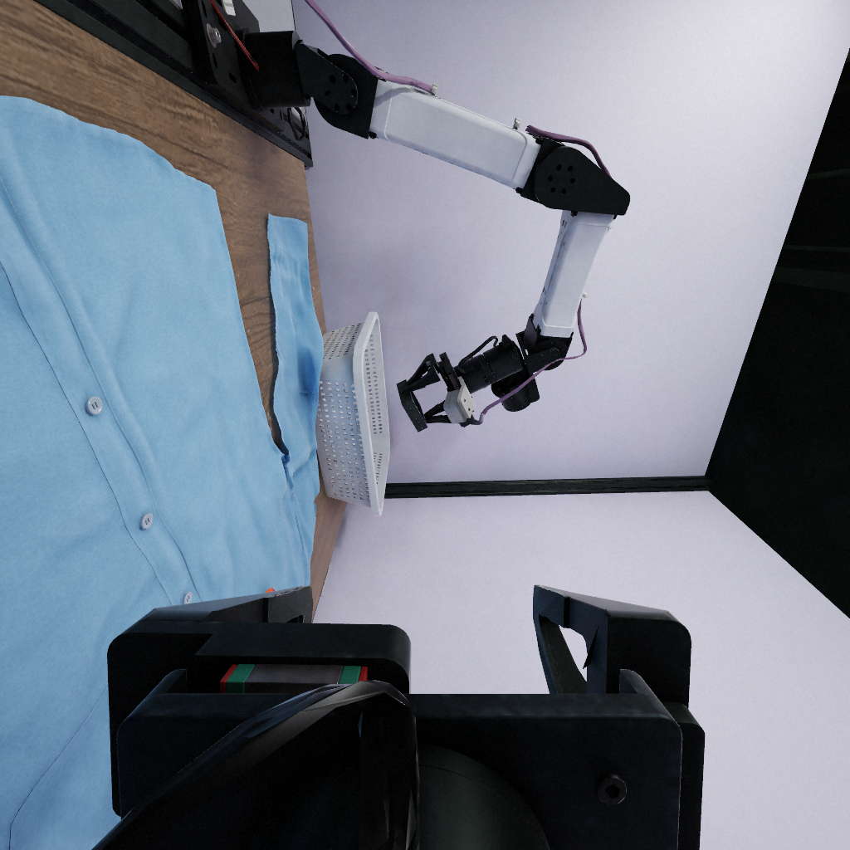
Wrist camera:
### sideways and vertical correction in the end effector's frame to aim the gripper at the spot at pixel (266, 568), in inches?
7.6 inches left / 4.6 inches down

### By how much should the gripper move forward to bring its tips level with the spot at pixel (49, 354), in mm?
45 millimeters

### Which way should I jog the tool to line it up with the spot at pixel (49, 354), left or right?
left

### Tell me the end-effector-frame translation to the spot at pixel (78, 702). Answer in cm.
19.5 centimeters left / 8.3 centimeters down / 4.4 centimeters forward

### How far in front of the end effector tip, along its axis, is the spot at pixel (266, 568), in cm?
29.8 centimeters

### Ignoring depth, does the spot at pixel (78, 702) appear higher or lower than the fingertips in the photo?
lower

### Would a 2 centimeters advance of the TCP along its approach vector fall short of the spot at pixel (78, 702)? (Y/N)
Y

